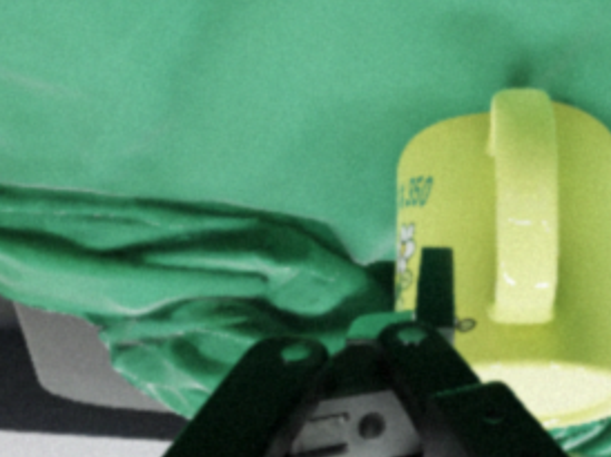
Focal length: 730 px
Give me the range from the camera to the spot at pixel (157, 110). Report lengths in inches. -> I'd say 10 inches.
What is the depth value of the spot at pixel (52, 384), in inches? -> Depth: 24 inches.
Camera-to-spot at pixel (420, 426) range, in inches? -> Approximately 4 inches.
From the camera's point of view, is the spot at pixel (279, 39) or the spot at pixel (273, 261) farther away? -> The spot at pixel (273, 261) is the farther one.
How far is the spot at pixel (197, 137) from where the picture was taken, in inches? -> 11 inches.
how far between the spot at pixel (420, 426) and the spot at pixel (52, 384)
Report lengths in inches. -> That's roughly 22 inches.
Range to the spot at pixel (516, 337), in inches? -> The depth is 8 inches.
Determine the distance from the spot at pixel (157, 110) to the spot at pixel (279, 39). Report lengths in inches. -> approx 2 inches
